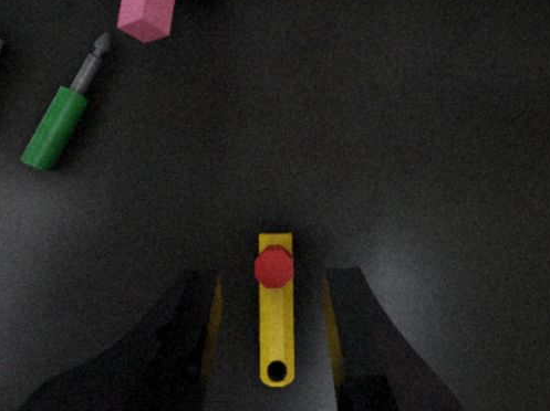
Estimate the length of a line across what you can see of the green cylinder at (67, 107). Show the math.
Actual size ≈ 8.3 cm
Endpoints: (35, 166), (109, 33)
Size in pixels = √((109 − 35)² + (166 − 33)²) = 152 px
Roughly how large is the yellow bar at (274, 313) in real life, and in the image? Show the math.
Actual size ≈ 7.4 cm
Endpoints: (273, 233), (275, 386)
Size in pixels = √((275 − 273)² + (386 − 233)²) = 153 px
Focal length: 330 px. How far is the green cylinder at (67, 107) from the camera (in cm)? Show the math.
Distance from the camera = focal length × actual size ÷ size in pixels = 330 × 8.3 ÷ 152 = 18.0 cm
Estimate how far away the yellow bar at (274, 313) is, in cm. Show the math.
Distance from the camera = focal length × actual size ÷ size in pixels = 330 × 7.4 ÷ 153 = 16.0 cm
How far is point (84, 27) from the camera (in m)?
0.20
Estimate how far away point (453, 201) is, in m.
0.19
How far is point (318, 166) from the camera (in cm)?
18.8
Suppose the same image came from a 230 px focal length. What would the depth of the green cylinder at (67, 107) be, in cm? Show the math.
Distance from the camera = focal length × actual size ÷ size in pixels = 230 × 8.3 ÷ 152 = 12.6 cm
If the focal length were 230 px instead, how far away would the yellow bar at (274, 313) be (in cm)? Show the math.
Distance from the camera = focal length × actual size ÷ size in pixels = 230 × 7.4 ÷ 153 = 11.1 cm
